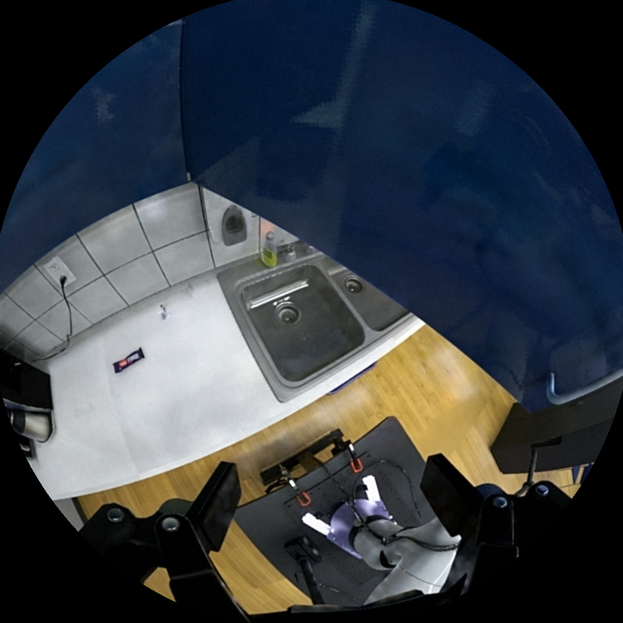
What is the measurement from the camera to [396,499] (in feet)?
1.589

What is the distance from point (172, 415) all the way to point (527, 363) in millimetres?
788

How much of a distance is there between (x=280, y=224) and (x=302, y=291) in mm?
833

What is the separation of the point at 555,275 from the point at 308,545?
0.748 metres

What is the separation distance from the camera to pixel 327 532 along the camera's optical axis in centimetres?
39.7

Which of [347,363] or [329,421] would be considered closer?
[347,363]

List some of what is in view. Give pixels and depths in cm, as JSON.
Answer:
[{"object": "dispenser", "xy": [236, 226], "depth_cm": 59.9}]

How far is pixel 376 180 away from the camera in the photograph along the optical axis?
10.6 centimetres

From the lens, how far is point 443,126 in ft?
0.207

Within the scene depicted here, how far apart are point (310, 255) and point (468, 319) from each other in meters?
0.872

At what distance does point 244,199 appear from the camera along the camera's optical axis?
0.177 meters

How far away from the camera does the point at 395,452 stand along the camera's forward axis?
577mm

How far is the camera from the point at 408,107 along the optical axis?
0.214 feet

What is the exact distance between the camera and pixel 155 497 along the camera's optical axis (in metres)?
0.851

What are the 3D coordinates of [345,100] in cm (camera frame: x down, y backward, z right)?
(-11.0, -7.7, 1.8)

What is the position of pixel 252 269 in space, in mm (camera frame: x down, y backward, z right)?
(-168, -859, -236)

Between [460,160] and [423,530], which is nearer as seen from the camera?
[460,160]

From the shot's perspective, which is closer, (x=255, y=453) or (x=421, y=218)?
(x=421, y=218)
